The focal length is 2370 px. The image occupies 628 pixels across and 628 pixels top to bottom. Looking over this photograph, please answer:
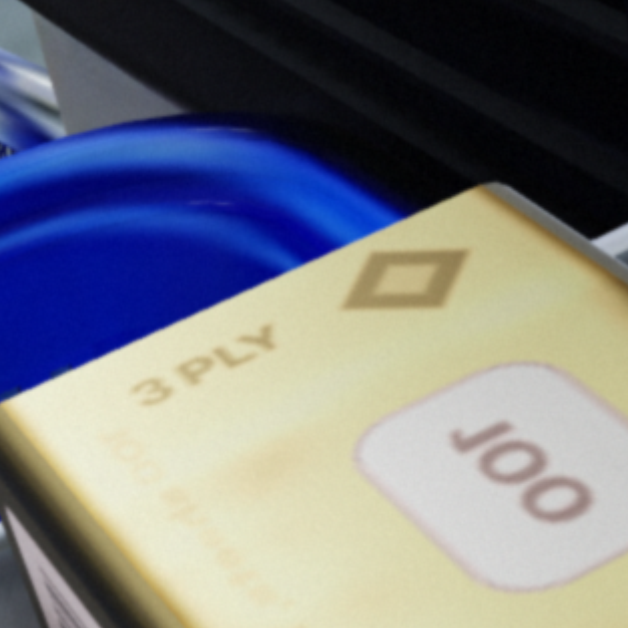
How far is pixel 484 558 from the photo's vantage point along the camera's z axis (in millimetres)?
216

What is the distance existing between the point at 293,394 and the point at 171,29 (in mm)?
781

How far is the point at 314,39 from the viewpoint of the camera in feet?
3.020

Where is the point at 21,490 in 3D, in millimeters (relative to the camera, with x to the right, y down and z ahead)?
(-30, 18, 247)

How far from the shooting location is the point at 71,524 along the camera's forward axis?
23.7cm

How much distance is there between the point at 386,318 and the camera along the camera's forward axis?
0.839ft

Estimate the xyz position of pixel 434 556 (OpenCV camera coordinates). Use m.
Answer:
(0.011, 0.022, 0.218)

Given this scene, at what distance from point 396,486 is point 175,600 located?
0.024 meters

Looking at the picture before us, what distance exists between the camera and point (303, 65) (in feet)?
3.006

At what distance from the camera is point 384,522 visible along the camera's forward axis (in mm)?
224

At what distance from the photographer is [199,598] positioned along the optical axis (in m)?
0.221

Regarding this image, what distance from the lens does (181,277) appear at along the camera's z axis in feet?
2.747

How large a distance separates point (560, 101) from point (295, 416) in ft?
1.738

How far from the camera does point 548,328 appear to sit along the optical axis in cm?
24.7

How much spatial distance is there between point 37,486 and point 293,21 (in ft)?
2.293

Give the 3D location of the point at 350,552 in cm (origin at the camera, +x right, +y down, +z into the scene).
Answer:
(0.3, 2.2, 22.2)
